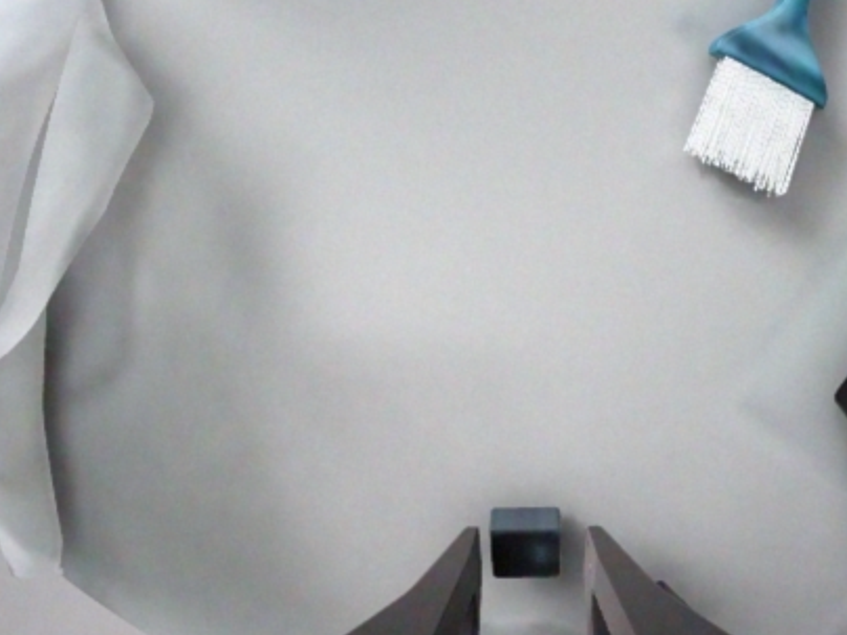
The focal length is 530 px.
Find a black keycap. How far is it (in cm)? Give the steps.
Location: (516, 554)
Endpoints: (490, 542), (561, 542)
Size in pixels = 561 - 490 = 71 px
True size: about 1.6 cm
Distance from the camera = focal length * true size / size in pixels = 530 * 1.6 / 71 = 11.9 cm
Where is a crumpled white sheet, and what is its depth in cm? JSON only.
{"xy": [11, 51], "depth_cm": 6.6}
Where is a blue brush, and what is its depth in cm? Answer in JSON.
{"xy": [766, 135], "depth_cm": 8.1}
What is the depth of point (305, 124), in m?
0.088
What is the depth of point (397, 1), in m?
0.079
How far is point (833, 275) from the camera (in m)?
0.096
